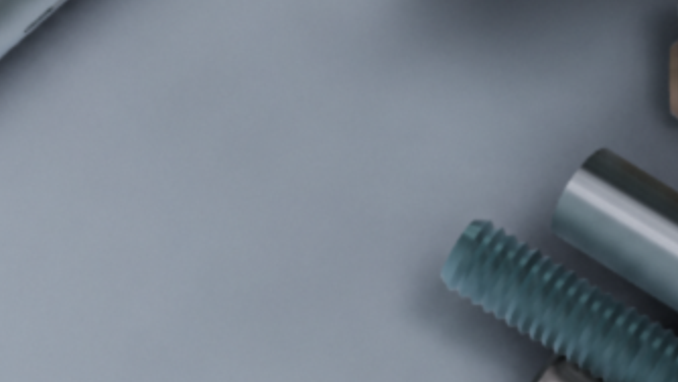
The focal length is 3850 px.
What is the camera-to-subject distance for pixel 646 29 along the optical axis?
372 mm

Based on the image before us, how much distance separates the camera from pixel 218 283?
0.363 meters

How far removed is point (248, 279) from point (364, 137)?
1.8 centimetres

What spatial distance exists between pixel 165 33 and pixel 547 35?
0.122 ft

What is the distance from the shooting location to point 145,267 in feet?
1.197

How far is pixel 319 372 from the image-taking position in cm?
35.8

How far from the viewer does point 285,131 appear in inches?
14.57

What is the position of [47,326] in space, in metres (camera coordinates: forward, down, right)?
(0.363, 0.013, -0.027)

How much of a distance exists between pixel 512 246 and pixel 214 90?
1.72 inches

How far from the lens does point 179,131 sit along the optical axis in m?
0.371

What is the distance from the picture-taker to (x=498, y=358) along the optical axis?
357 millimetres

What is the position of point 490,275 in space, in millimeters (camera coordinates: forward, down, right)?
(341, 7, 13)

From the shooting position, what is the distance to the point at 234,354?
360 millimetres

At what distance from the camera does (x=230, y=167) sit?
369mm

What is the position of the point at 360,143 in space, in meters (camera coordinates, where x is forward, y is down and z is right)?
(0.369, -0.005, 0.002)
